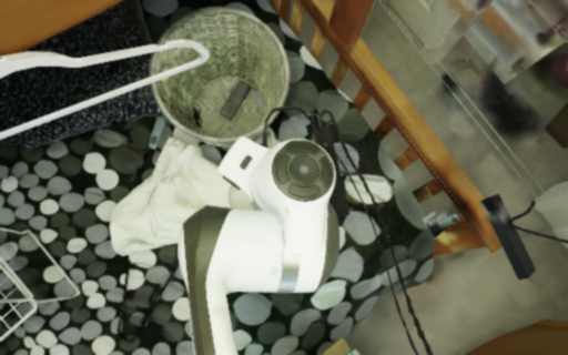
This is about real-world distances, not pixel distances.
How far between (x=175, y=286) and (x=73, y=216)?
1.002 feet

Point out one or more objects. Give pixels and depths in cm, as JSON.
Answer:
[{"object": "clothes hanger", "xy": [42, 59], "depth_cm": 50.8}, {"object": "white wire shelf rack", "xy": [59, 298], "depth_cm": 96.9}]

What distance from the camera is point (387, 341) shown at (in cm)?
181.9

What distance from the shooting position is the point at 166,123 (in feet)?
3.798

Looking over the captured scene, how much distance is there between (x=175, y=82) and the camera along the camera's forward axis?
1.035 m

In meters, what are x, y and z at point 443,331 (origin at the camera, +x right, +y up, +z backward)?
(0.654, -0.631, -1.848)

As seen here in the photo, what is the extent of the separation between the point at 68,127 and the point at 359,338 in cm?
135.0

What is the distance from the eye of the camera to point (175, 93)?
1043 mm

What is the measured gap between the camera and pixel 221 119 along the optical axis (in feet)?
3.782

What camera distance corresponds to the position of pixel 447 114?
2.088 m

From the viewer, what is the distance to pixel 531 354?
4.856 feet

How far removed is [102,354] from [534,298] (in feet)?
5.696

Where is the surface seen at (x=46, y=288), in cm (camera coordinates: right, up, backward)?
(-54.8, -25.7, -103.6)

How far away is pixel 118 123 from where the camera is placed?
1.120 metres

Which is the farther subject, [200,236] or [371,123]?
[371,123]

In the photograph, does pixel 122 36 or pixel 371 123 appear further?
pixel 371 123

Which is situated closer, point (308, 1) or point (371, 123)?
point (308, 1)

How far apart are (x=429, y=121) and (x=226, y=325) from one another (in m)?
1.833
